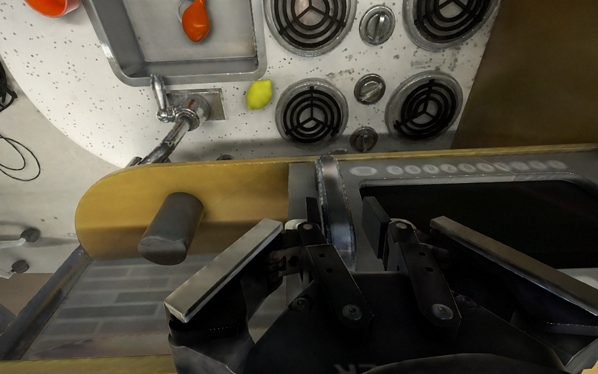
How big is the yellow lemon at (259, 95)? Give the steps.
Physical size: about 4.5 cm
Edge pixels: (258, 80), (260, 109)
Size in pixels = sqrt((260 - 258)^2 + (109 - 80)^2) = 29 px
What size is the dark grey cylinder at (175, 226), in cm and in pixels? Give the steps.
Physical size: about 7.2 cm
Edge pixels: (154, 262), (194, 196)
Size in pixels = sqrt((194 - 154)^2 + (262 - 196)^2) = 77 px
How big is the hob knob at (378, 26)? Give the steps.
Physical size: about 3.5 cm
Edge pixels: (371, 16), (385, 35)
Size in pixels = sqrt((385 - 371)^2 + (35 - 16)^2) = 24 px
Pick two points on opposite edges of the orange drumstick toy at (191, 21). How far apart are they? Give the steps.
Physical size: about 4.5 cm
Edge pixels: (181, 23), (208, 18)
Size in pixels = sqrt((208 - 181)^2 + (23 - 18)^2) = 27 px
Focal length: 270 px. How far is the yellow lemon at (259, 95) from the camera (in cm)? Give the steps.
Distance from the camera = focal length * physical size / size in pixels = 270 * 4.5 / 29 = 41.9 cm
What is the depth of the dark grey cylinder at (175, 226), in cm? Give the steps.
Distance from the camera = focal length * physical size / size in pixels = 270 * 7.2 / 77 = 25.2 cm
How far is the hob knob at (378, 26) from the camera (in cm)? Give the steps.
Distance from the camera = focal length * physical size / size in pixels = 270 * 3.5 / 24 = 39.4 cm
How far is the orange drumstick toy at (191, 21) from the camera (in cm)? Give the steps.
Distance from the camera = focal length * physical size / size in pixels = 270 * 4.5 / 27 = 45.0 cm
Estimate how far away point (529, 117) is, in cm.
35.1
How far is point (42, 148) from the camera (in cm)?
114.1
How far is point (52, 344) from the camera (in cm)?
26.3
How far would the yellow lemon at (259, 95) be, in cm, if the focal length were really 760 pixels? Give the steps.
Distance from the camera = focal length * physical size / size in pixels = 760 * 4.5 / 29 = 117.9 cm
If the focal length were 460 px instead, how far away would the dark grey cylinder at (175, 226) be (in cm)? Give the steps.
Distance from the camera = focal length * physical size / size in pixels = 460 * 7.2 / 77 = 43.0 cm
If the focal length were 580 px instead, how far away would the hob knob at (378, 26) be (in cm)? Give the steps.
Distance from the camera = focal length * physical size / size in pixels = 580 * 3.5 / 24 = 84.6 cm
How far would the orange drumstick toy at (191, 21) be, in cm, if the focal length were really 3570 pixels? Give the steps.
Distance from the camera = focal length * physical size / size in pixels = 3570 * 4.5 / 27 = 595.0 cm
